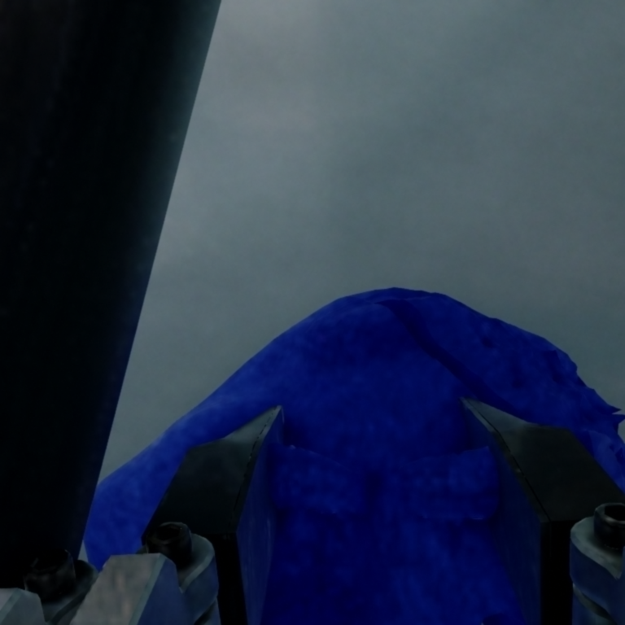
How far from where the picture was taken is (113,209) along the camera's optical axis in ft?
0.288

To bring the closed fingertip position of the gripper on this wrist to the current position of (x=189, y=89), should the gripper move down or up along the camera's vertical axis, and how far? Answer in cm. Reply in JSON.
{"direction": "up", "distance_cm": 6.4}

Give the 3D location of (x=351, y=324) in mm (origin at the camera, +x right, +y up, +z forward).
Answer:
(10, -3, 151)

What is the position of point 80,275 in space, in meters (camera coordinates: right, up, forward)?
(-0.031, 0.005, 0.081)

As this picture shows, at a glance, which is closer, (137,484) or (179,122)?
(179,122)

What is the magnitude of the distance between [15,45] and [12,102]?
1.1 cm

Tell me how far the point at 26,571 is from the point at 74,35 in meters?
0.074

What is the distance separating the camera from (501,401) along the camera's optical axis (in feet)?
0.432

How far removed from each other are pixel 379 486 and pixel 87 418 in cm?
6.0

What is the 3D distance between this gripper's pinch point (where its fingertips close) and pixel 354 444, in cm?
1.1

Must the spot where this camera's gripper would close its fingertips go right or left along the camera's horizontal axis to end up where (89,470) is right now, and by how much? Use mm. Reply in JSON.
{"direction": "left", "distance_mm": 43}

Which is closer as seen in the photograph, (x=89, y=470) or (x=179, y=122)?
(x=89, y=470)

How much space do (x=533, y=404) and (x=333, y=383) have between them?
0.044 metres

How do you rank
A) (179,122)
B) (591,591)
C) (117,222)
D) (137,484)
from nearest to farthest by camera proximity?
(591,591) → (117,222) → (179,122) → (137,484)

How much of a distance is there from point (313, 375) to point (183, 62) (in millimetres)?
76

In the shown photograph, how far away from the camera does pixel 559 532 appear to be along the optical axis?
7.6cm

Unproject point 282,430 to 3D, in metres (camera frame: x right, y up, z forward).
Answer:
(-0.006, -0.026, 0.133)

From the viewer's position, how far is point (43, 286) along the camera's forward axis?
0.253 ft

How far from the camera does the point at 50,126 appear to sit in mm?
85

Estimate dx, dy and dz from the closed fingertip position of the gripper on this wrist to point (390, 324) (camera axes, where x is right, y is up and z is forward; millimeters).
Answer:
(6, 20, 12)

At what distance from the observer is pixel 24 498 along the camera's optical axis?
71 mm

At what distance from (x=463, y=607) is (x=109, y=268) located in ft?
0.304

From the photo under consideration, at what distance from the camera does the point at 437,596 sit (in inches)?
4.60

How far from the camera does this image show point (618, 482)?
111 millimetres

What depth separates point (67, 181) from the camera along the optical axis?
0.083 meters

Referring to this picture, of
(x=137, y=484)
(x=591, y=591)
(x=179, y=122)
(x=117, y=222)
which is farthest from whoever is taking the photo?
(x=137, y=484)
